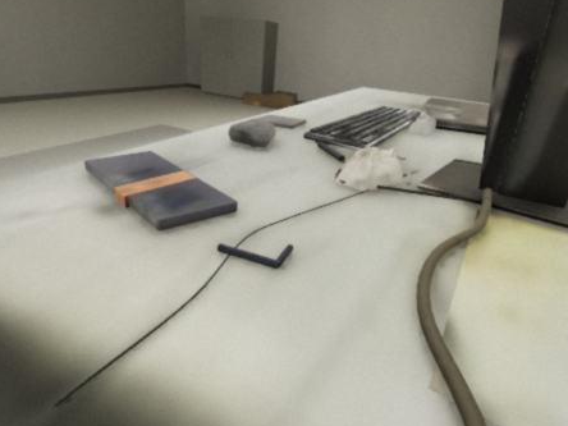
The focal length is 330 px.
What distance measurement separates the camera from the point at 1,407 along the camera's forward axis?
0.13m

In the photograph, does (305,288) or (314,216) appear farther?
(314,216)

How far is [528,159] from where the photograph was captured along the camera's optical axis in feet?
1.18

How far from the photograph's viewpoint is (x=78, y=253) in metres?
0.23

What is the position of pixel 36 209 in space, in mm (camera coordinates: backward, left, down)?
(-278, 211, -3)

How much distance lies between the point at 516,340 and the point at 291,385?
136mm

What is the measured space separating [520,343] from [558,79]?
0.921 ft

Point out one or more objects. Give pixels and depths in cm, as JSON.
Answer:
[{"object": "crumpled wrapper", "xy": [360, 170], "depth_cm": 39.4}, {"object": "flat case", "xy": [146, 175], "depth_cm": 33.4}, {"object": "screen", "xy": [559, 24], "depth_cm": 30.9}, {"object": "keyboard", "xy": [351, 136], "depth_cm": 56.6}]

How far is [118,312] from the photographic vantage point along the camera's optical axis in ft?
0.60

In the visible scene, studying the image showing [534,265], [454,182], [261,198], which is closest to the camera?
[534,265]

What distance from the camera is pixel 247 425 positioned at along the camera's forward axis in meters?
0.14

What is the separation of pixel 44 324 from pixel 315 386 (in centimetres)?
14.4

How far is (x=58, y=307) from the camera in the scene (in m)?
0.18

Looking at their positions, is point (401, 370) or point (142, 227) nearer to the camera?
point (401, 370)

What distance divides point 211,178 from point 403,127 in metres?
0.50

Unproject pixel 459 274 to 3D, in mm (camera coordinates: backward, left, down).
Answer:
(-246, -131, 46)

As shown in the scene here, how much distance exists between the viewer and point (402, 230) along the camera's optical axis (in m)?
0.30

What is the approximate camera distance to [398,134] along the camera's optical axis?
674 mm
